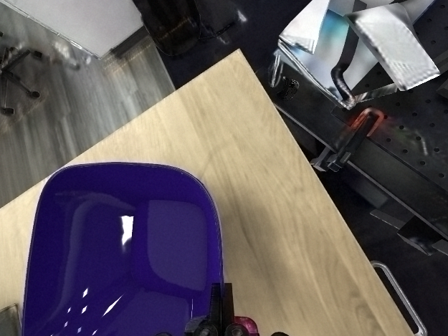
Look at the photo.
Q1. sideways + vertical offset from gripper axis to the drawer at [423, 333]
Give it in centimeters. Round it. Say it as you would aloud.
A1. right twenty-eight centimetres; down fourteen centimetres

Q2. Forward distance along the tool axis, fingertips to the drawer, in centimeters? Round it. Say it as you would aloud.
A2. fourteen centimetres

